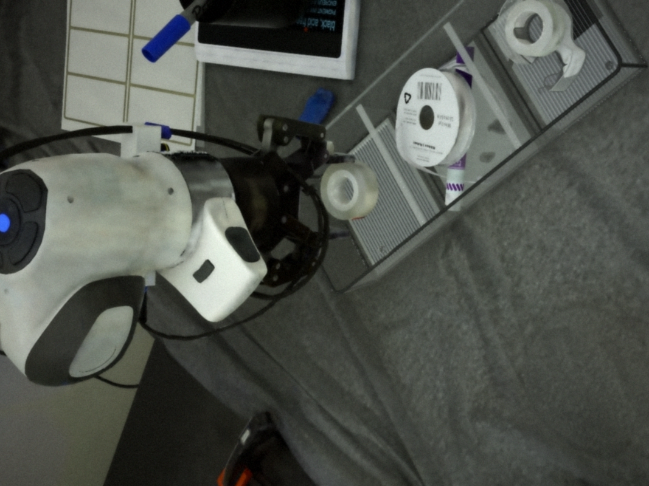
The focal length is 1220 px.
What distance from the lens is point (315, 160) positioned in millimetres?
1020

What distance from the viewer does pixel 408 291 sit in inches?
42.66

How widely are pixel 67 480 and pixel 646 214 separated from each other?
55.09 inches

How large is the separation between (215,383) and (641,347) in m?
0.473

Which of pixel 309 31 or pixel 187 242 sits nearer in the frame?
pixel 187 242

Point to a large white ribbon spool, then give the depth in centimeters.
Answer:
[424, 115], 103.0 centimeters

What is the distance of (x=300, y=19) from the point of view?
3.668 ft

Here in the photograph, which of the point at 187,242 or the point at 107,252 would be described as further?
the point at 187,242

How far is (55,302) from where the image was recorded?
84.1cm

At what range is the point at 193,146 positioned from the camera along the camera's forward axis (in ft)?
4.078

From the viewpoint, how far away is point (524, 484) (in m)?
1.020

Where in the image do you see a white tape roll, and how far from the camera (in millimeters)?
[357,211], 1086 millimeters

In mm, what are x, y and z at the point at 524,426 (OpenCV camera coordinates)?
(167, 153, 1013)

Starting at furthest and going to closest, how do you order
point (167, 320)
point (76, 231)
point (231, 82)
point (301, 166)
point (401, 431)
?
1. point (167, 320)
2. point (231, 82)
3. point (401, 431)
4. point (301, 166)
5. point (76, 231)

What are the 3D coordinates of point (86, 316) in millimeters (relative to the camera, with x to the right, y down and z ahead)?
(-164, 51, 846)

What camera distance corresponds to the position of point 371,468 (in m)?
1.111

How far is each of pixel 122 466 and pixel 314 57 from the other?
53.4cm

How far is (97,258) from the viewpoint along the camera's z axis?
0.828 meters

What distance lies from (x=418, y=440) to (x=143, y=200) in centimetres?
38.2
